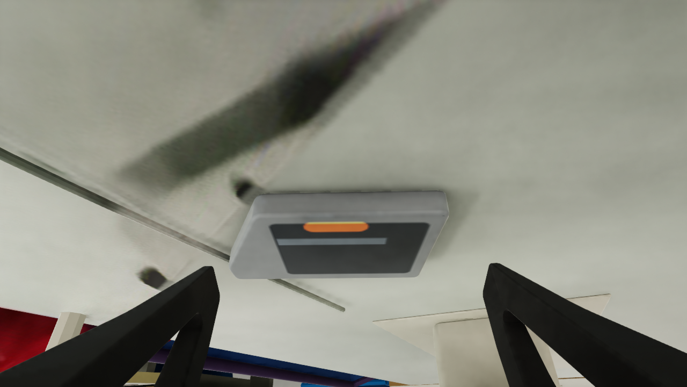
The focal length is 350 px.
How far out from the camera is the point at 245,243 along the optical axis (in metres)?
0.144

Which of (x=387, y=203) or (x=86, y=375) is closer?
(x=86, y=375)

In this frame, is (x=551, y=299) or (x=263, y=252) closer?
(x=551, y=299)

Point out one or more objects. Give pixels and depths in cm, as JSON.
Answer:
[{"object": "flat grey gadget", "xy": [300, 251], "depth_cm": 15.2}]

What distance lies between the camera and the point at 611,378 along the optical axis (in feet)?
0.211

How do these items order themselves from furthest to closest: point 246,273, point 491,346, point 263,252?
point 491,346
point 246,273
point 263,252

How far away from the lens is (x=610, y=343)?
0.066 meters

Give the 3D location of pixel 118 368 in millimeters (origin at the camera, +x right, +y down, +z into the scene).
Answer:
(-44, 34, 69)

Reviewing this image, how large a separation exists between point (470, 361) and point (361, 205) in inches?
8.36

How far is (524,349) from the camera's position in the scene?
99 millimetres

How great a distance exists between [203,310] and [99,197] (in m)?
0.060

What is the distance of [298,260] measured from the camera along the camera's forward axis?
6.32 inches

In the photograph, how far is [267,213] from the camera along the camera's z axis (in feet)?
0.413

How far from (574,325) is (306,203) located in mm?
85

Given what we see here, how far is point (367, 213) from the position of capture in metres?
0.125

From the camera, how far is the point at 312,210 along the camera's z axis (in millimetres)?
126

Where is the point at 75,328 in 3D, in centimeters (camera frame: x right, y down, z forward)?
(-20.6, 10.4, 27.2)

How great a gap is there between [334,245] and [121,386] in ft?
0.291
